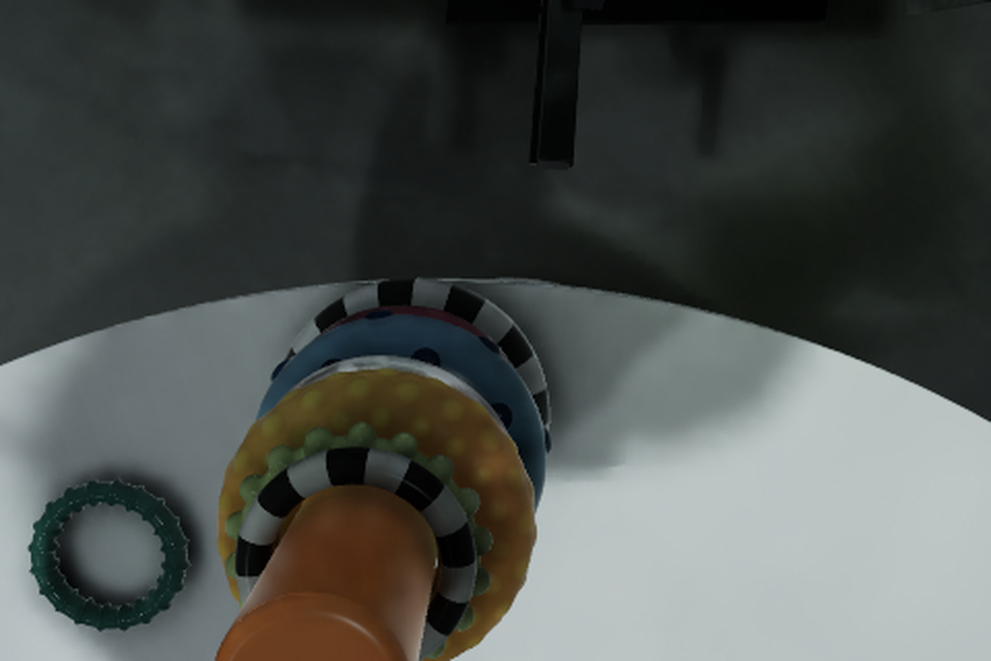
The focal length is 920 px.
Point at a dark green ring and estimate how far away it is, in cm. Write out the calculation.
Pixel: (91, 618)
Edge pixels: (45, 510), (173, 599)
Span in the image = √((173 − 45)² + (599 − 510)²) = 156 px
True span ≈ 6.0 cm
Depth = focal length × true span / span in the image = 920 × 6.0 / 156 = 35.4 cm
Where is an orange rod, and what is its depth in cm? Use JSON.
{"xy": [308, 651], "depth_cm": 17.6}
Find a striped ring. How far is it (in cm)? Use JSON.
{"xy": [407, 484], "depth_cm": 22.1}
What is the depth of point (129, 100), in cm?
133.2
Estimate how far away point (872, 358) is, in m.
1.393
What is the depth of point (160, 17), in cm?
131.6
